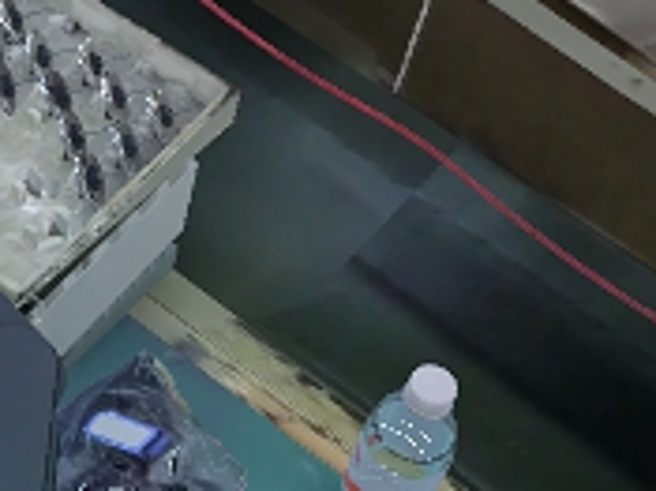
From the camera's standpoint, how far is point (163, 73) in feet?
4.611

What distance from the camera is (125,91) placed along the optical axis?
54.42 inches

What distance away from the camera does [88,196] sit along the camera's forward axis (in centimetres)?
130.2

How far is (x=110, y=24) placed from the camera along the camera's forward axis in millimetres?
1406

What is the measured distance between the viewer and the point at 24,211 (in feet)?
4.280

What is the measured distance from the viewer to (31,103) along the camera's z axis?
136.3 centimetres

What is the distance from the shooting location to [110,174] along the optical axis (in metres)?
1.310

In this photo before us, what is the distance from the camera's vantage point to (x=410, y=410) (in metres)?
1.222
